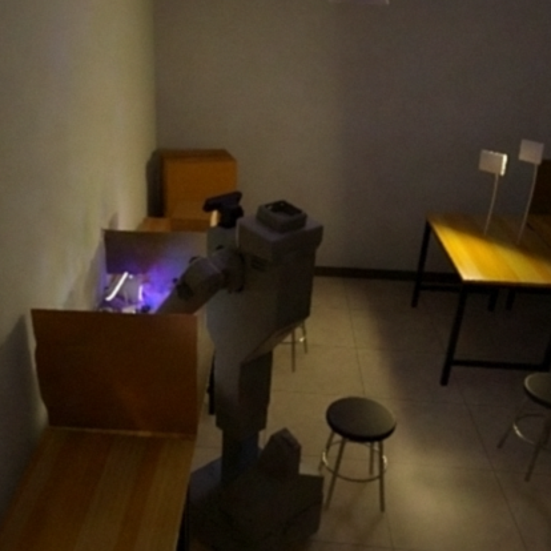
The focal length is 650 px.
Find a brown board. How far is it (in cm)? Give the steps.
Location: (124, 361)
Endpoints: (36, 367), (196, 374)
Apparent size = √((196 − 36)² + (374 − 367)²) = 160 px
Real size ≈ 58.2 cm
Depth = focal length × real size / apparent size = 650 × 58.2 / 160 = 236.4 cm
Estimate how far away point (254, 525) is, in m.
2.58
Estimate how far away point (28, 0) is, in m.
2.15
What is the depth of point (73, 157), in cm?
278.1
